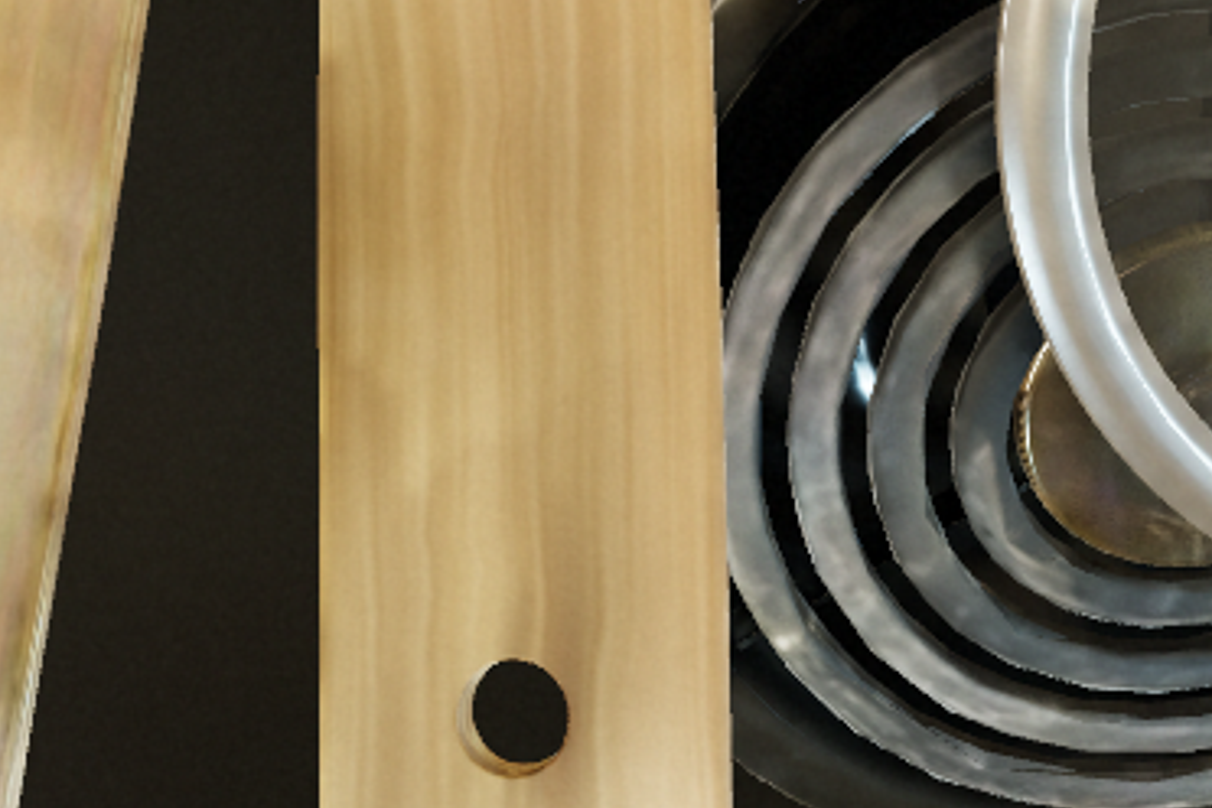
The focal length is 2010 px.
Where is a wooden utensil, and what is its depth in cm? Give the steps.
Position in the image: (493, 229)
Edges: (319, 387), (722, 387)
Apparent size = 722 - 319 = 403 px
True size ≈ 2.4 cm
Depth = focal length × true size / apparent size = 2010 × 2.4 / 403 = 12.0 cm
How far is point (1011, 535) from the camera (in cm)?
29.5
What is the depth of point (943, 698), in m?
0.31
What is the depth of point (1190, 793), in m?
0.32
